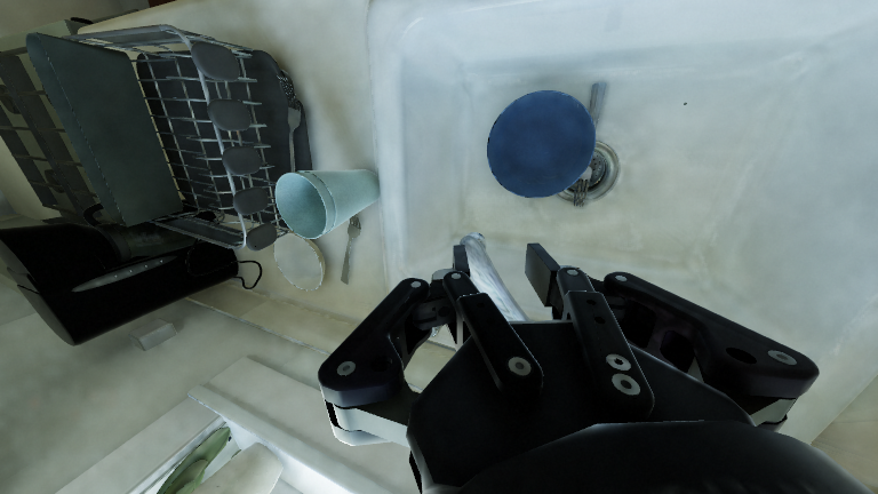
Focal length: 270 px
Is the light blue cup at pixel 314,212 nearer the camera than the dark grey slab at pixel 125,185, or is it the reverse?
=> the light blue cup
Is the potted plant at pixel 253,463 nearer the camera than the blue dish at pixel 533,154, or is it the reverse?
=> the potted plant
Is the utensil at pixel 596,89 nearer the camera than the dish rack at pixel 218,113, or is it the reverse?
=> the dish rack
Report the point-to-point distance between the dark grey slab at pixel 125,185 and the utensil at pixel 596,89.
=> approximately 87.4 centimeters
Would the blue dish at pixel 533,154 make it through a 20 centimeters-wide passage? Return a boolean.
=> true
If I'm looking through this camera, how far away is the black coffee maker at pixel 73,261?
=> approximately 49.1 centimeters
